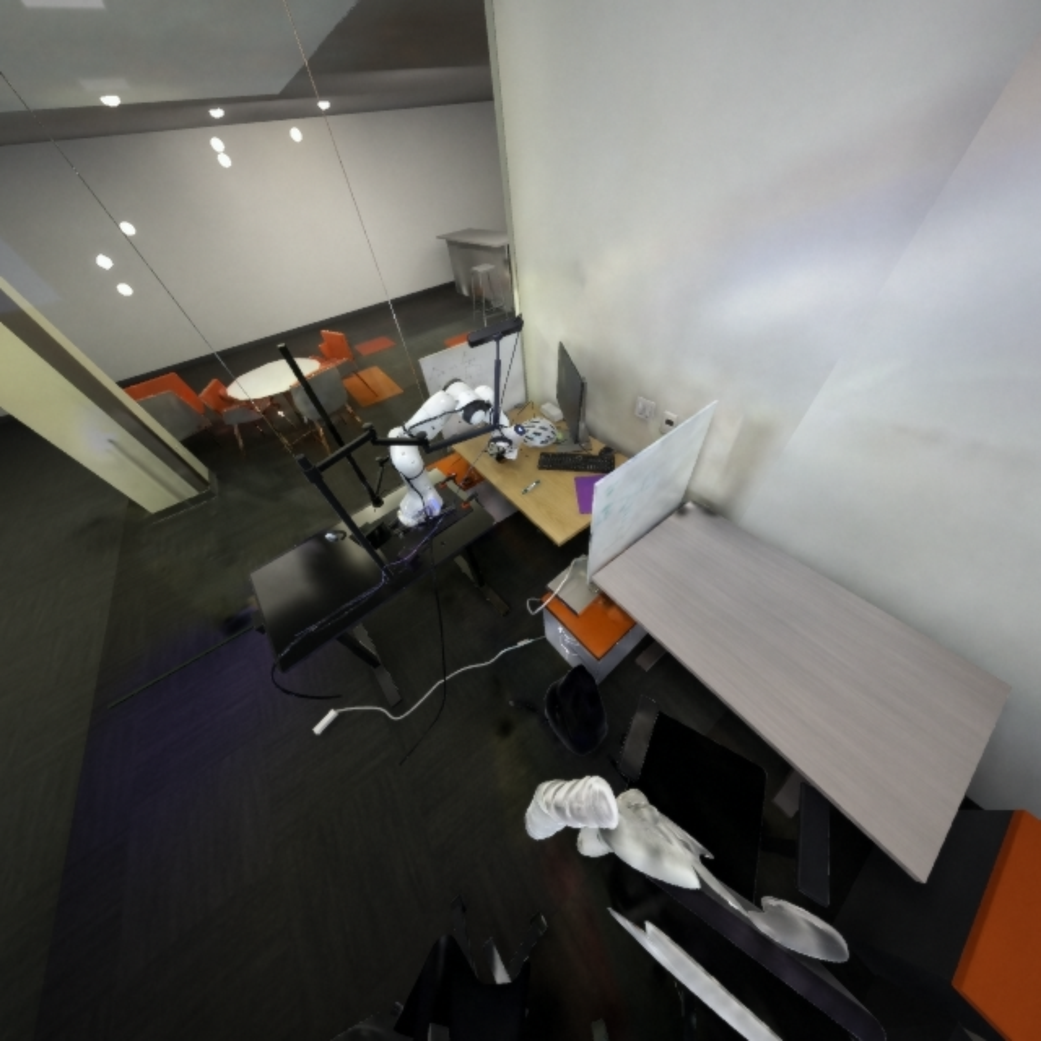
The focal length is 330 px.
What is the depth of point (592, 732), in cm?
151.8
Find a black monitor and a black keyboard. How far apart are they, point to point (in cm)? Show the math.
Black monitor: pixel (571, 394), depth ≈ 175.5 cm
Black keyboard: pixel (592, 466), depth ≈ 189.9 cm
Offset across the image ≈ 38.9 cm
Depth offset = 189.9 - 175.5 = 14.4 cm
Distance = √(offset across the image² + depth offset²) = √(38.9² + 14.4²) = 41.5 cm
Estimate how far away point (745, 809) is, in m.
1.15
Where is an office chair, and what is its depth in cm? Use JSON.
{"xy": [457, 963], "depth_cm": 96.8}
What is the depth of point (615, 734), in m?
1.70
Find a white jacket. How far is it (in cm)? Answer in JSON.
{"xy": [640, 828], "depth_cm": 73.2}
